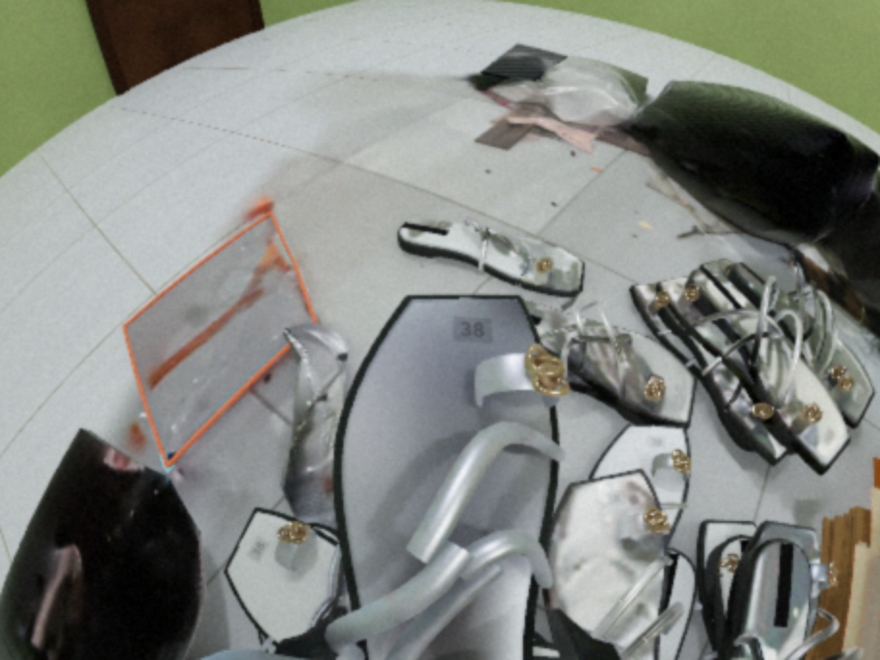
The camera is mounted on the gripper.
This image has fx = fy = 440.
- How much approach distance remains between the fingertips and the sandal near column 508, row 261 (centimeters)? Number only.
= 39.5
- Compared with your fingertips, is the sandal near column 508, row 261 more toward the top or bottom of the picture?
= top
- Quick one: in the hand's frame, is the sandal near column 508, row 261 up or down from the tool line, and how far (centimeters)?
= up: 20.0
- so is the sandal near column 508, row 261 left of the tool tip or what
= no
